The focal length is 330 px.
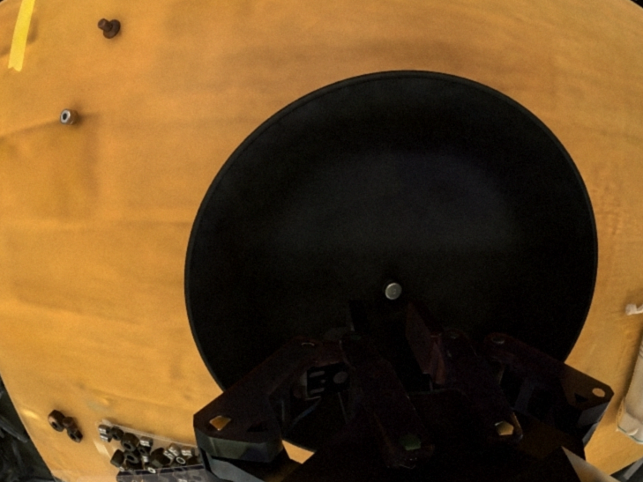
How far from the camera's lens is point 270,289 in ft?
0.606

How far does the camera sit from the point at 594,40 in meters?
0.159

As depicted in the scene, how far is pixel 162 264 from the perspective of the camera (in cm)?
20.0

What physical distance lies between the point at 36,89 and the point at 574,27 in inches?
16.56

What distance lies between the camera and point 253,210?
0.526 feet

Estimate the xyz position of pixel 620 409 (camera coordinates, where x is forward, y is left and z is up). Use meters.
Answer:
(0.223, -0.335, -0.189)

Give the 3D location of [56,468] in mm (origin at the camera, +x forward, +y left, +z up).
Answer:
(268, 364, -315)

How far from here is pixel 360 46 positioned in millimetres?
170

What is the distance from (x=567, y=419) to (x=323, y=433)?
120mm

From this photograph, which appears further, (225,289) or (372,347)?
(225,289)

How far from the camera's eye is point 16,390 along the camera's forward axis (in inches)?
9.36

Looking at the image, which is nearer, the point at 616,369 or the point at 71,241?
the point at 71,241

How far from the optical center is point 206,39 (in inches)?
6.63

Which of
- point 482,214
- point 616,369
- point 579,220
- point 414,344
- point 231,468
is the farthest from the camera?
point 616,369

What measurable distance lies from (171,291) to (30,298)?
16.0 cm

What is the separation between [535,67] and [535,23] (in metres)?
0.036

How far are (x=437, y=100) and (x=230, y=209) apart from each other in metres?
0.098

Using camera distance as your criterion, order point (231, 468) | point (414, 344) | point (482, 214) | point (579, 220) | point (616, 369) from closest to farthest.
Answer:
1. point (231, 468)
2. point (579, 220)
3. point (414, 344)
4. point (482, 214)
5. point (616, 369)

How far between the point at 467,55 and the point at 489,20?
0.117 feet

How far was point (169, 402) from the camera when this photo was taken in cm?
22.6

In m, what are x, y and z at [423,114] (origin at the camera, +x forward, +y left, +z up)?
(0.140, -0.047, 0.058)

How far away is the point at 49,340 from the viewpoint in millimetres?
218
